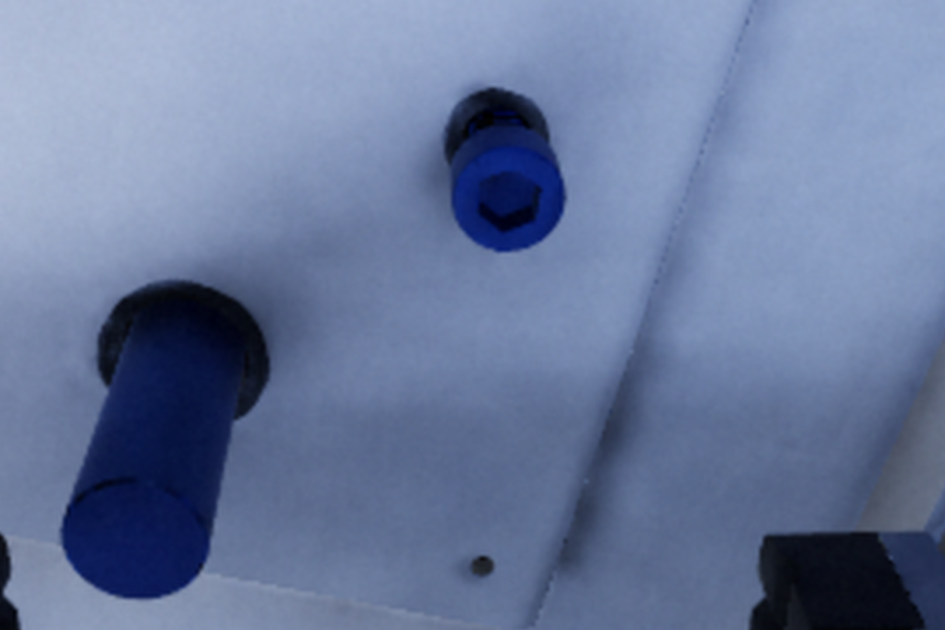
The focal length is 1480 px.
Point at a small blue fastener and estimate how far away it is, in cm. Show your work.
Location: (519, 197)
Endpoints: (451, 206), (556, 154)
Size in pixels = √((556 - 451)² + (206 - 154)²) = 117 px
Physical size ≈ 1.3 cm
Depth = focal length · physical size / size in pixels = 1480 · 1.3 / 117 = 16.4 cm
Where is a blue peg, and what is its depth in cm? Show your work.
Location: (162, 523)
Endpoints: (94, 428), (223, 471)
Size in pixels = √((223 - 94)² + (471 - 428)²) = 136 px
Physical size ≈ 1.5 cm
Depth = focal length · physical size / size in pixels = 1480 · 1.5 / 136 = 16.3 cm
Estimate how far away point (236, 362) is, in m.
0.187
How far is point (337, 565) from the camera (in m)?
0.208
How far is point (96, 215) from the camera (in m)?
0.183
